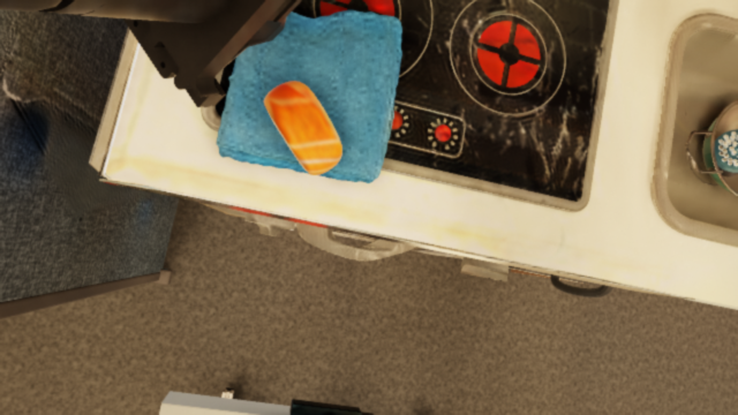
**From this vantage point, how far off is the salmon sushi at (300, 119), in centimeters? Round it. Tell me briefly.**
The distance from the camera to the salmon sushi at (300, 119) is 27 cm.

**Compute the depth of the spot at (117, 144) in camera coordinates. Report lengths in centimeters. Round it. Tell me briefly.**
The spot at (117, 144) is at a depth of 29 cm.

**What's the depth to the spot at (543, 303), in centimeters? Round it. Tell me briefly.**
The z-distance from the camera to the spot at (543, 303) is 107 cm.

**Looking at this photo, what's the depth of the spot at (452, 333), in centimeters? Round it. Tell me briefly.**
The distance between the lens and the spot at (452, 333) is 103 cm.

